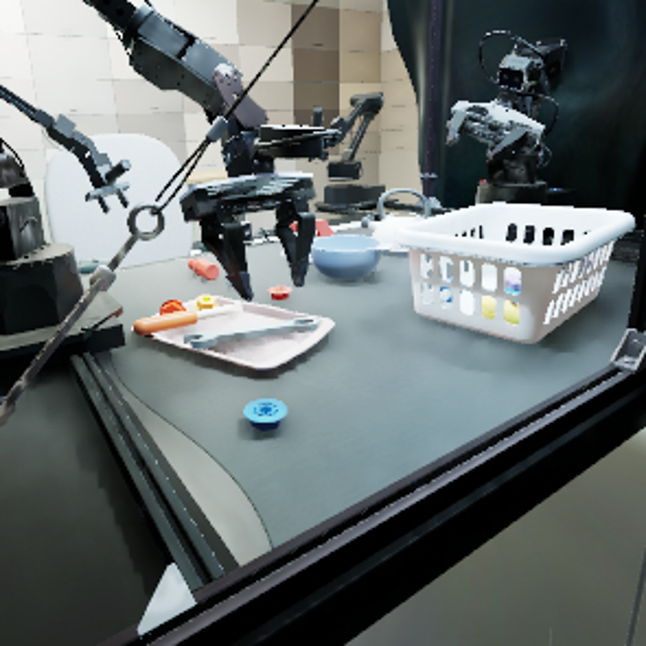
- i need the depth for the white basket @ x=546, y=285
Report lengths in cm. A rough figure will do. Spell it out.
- fifty-three centimetres
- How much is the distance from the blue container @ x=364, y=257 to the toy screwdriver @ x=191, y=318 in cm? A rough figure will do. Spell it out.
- thirty-one centimetres
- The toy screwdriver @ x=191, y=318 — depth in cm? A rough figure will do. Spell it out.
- fifty-nine centimetres
